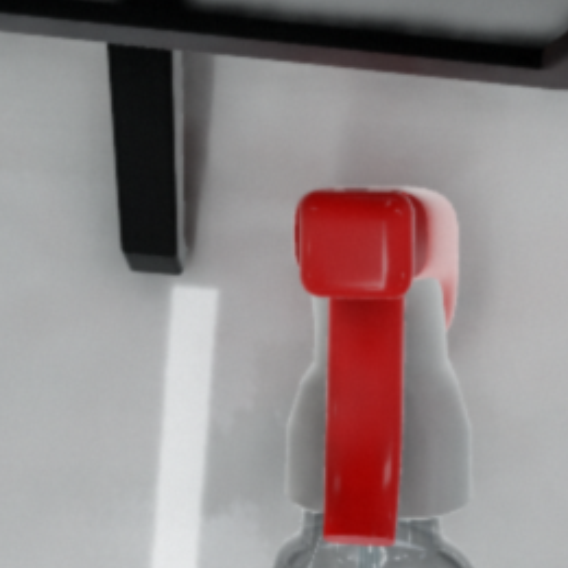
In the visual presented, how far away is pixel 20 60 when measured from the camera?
22.1cm

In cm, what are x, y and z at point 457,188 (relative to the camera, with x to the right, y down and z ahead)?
(3.9, -2.1, 21.8)

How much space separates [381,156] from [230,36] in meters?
0.07

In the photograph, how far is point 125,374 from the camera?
0.22m

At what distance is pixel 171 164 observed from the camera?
19.5 centimetres

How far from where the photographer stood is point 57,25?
167mm

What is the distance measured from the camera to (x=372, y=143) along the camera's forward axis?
219 mm

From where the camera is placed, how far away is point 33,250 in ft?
0.73

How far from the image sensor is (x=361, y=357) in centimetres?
15.0

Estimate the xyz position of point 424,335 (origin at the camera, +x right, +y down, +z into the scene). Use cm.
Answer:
(2.4, 0.9, 16.6)

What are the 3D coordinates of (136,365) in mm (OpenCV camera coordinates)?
(-33, 19, 222)

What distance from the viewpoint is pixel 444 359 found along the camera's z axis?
0.18 metres

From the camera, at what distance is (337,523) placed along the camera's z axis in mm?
146
